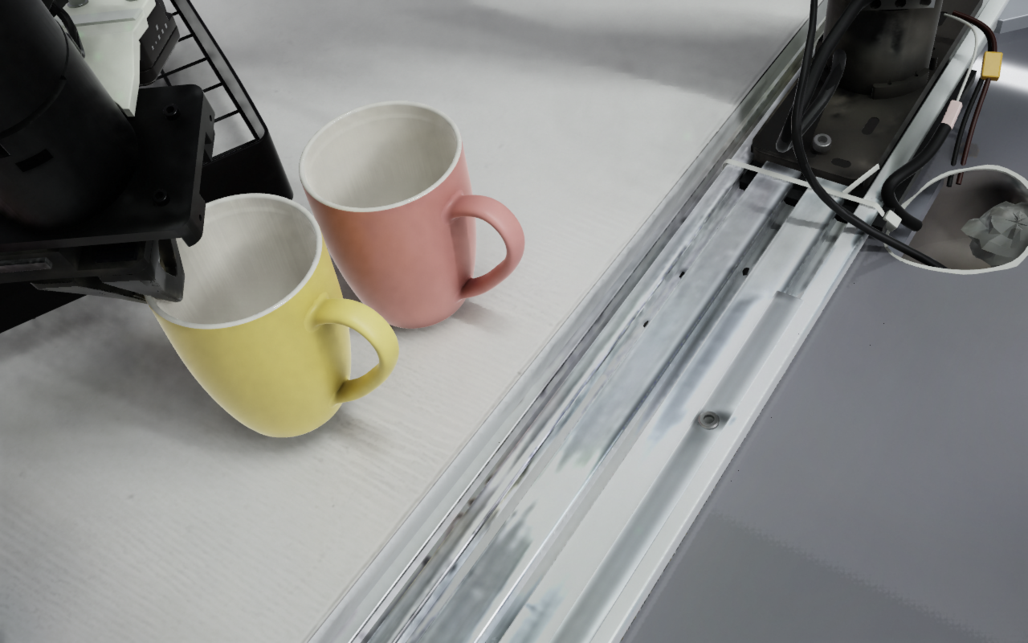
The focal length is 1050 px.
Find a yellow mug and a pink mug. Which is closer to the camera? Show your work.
Yellow mug: pixel (267, 370), depth ≈ 46.4 cm
Pink mug: pixel (401, 151), depth ≈ 56.8 cm
Comparison: 46.4 < 56.8
Closer: yellow mug
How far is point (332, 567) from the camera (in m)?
0.49
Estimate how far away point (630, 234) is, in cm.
60.5
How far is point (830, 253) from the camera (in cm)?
55.9
